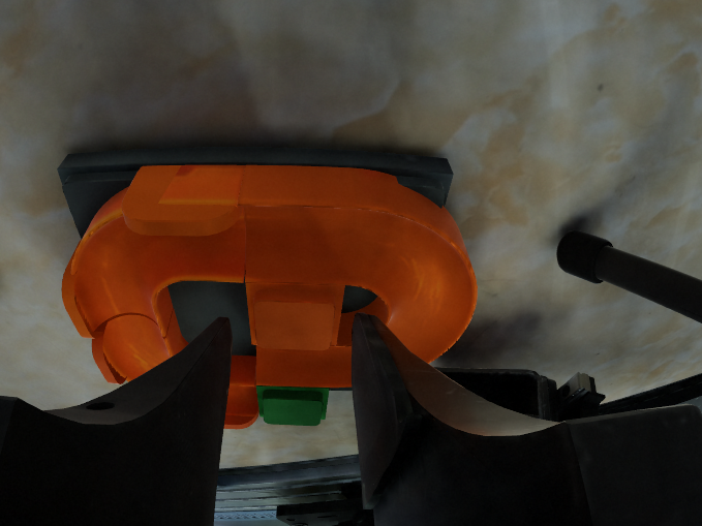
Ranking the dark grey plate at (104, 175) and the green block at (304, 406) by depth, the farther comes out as the green block.
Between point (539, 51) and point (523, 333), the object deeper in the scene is point (523, 333).
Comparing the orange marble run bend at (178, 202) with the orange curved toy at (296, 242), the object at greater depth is the orange curved toy.
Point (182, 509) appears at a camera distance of 8cm.
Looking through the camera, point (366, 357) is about 12cm away.
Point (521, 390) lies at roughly 20cm from the camera.
